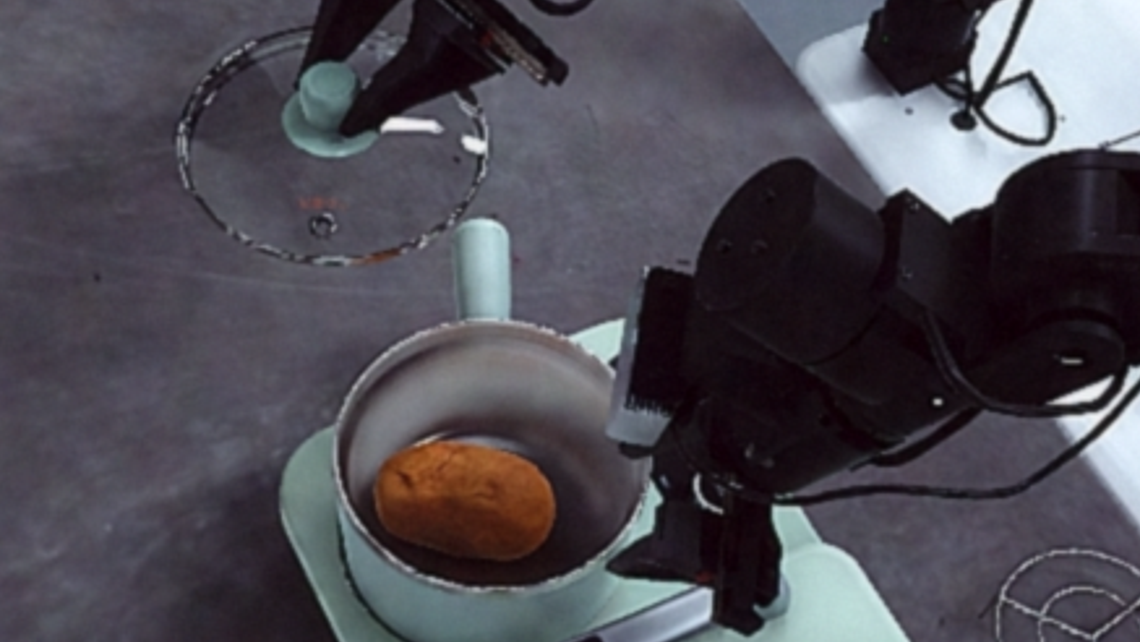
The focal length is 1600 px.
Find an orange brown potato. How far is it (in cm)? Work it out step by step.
Position in the image: (465, 486)
Edges: (375, 487), (555, 512)
Apparent span = √((555 - 375)² + (512 - 487)²) = 182 px
Real span ≈ 9.4 cm
Distance from the camera = focal length × real span / apparent span = 1600 × 9.4 / 182 = 82.6 cm
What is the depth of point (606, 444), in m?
0.854
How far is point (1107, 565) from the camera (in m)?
0.955
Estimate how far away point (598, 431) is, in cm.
85.5
